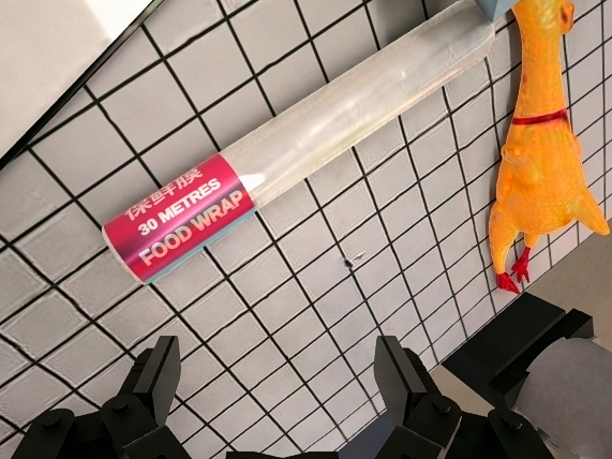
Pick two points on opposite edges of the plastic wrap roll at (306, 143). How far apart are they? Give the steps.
Real size ≈ 4.4 cm
Endpoints: (285, 110), (321, 166)
Size in the image = √((321 - 285)² + (166 - 110)²) = 67 px
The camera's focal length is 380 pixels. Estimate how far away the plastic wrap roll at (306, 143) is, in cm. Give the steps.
Depth = focal length × real size / size in the image = 380 × 4.4 / 67 = 25.0 cm
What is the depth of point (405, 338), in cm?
41.6
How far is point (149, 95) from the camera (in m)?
0.24
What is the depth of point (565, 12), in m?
0.30
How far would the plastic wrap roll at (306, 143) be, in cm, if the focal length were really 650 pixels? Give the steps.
Depth = focal length × real size / size in the image = 650 × 4.4 / 67 = 42.7 cm
